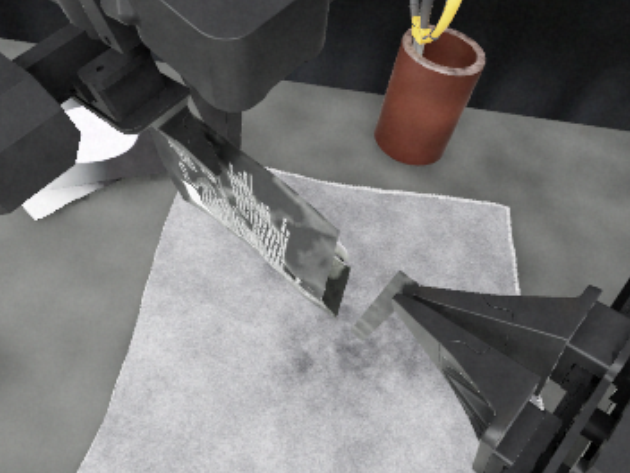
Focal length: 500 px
Can you tell how far the spot at pixel (278,40) is from the camera (cm)? Roughly is fine. The spot at pixel (278,40) has a depth from the camera of 14cm.
i need the depth for the brown cup at (442,94)
(in cm) Roughly is fine. The camera's distance to the brown cup at (442,94) comes out to 46cm.
Which one is farther, camera-wise: the spot at pixel (269,335) or the spot at pixel (534,416)? Between the spot at pixel (534,416) and the spot at pixel (269,335), the one that lies farther from the camera is the spot at pixel (269,335).
What is the depth separation between the spot at pixel (31,144) and the spot at pixel (575,214), the farther of the two (cm)? Roughly is fine. The spot at pixel (575,214) is farther from the camera than the spot at pixel (31,144) by 37cm.
Any idea how far the brown cup at (442,94) is from the spot at pixel (31,144) (cm)? Roughly is fine. The Euclidean distance from the brown cup at (442,94) to the spot at pixel (31,144) measures 38cm.
